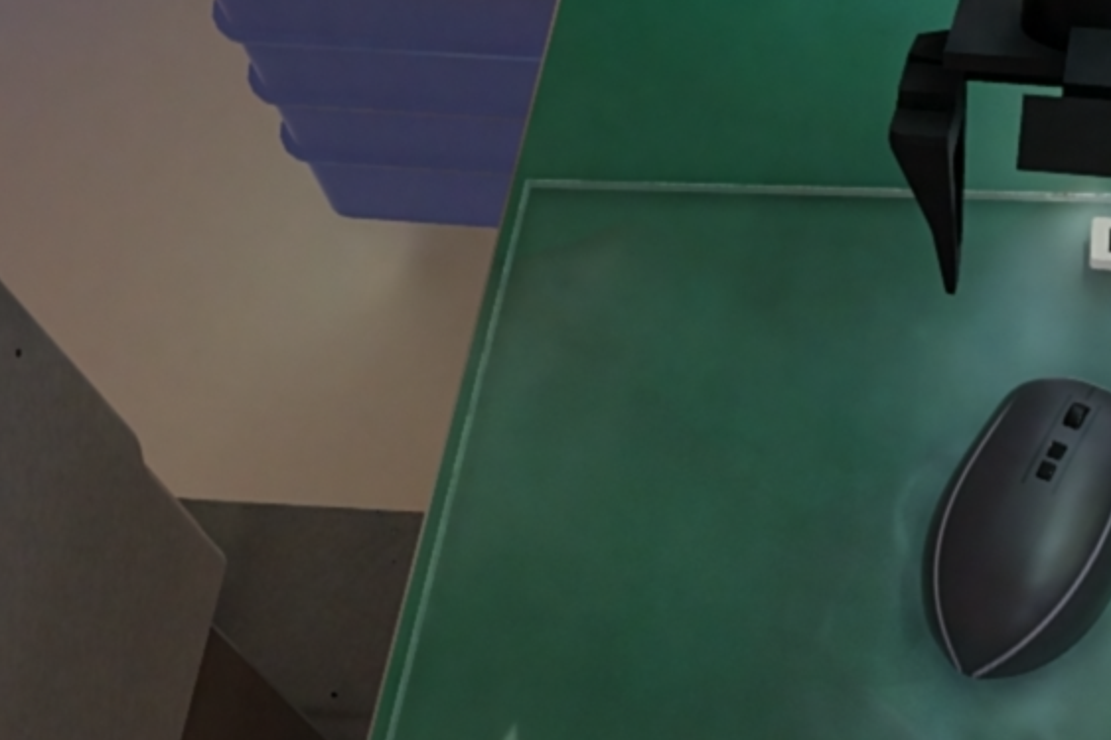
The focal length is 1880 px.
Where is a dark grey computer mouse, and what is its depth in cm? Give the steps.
Position in the image: (1066, 446)
Edge pixels: (963, 672), (1104, 389)
Apparent size = sqrt((1104 - 963)^2 + (672 - 389)^2) = 316 px
Actual size ≈ 12.4 cm
Distance from the camera = focal length * actual size / apparent size = 1880 * 12.4 / 316 = 73.8 cm
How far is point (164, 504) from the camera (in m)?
0.951
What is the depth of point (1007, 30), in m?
0.623
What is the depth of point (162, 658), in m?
0.958
